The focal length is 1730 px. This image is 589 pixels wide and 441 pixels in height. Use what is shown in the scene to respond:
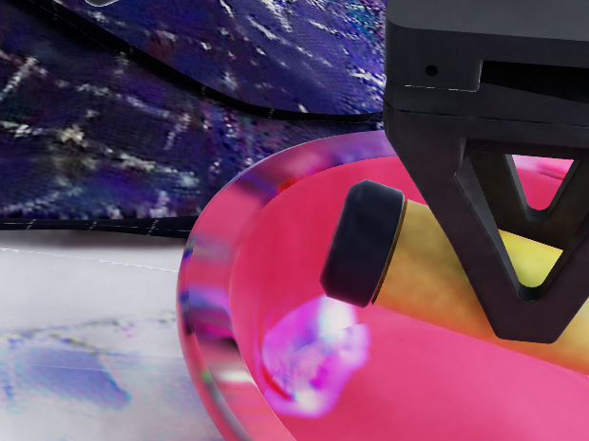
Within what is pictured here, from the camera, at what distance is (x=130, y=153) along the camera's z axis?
51.6 cm

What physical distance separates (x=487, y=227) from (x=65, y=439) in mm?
124

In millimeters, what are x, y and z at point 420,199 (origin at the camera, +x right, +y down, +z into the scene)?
(36, -6, 494)

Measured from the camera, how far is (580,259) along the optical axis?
0.39 metres

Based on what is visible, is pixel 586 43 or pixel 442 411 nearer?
pixel 586 43

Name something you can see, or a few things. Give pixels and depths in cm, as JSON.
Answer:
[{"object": "transparent rectangular sheet", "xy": [36, 297], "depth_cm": 46.7}]

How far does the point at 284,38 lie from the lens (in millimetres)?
571

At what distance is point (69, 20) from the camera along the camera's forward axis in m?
0.56

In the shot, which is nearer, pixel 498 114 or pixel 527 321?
pixel 498 114

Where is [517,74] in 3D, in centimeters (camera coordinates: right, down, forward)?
(4.7, -3.1, 36.2)

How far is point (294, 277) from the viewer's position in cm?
47.5

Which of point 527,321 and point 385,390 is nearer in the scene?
point 527,321

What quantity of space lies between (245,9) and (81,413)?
0.599ft

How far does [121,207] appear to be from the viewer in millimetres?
497

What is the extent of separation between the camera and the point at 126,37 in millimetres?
552

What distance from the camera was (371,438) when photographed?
46.2 cm

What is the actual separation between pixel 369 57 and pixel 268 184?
13.4 centimetres

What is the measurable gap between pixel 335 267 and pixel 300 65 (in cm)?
16.1
